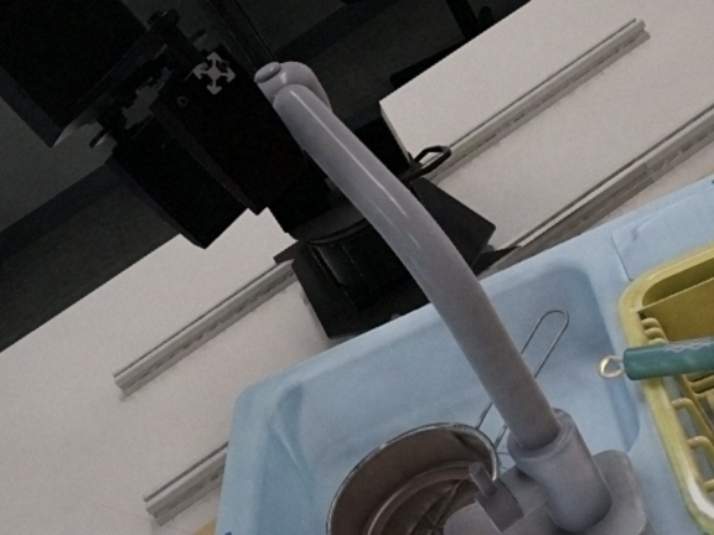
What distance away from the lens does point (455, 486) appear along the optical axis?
0.587 m

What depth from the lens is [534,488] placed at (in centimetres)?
40.2

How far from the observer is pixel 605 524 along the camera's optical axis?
410mm

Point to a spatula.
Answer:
(707,348)

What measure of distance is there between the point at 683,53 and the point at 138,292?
1.935 ft

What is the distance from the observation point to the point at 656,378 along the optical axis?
1.550 feet

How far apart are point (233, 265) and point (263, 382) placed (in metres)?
0.419

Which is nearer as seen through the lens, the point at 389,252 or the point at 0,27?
the point at 0,27

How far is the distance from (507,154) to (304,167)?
61.5 centimetres

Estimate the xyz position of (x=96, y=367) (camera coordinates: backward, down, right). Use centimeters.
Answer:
(-103.4, 9.7, -25.3)

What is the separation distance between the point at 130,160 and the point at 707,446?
0.840 feet

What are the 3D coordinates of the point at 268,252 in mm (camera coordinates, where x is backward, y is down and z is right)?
(-1044, -15, -86)

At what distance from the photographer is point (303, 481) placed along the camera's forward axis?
62.6cm

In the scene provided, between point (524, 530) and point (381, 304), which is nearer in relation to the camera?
point (524, 530)

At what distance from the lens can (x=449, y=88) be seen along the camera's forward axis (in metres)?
1.140

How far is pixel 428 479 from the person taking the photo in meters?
0.602

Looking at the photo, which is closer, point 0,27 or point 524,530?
point 0,27

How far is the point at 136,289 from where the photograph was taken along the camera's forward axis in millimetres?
1137
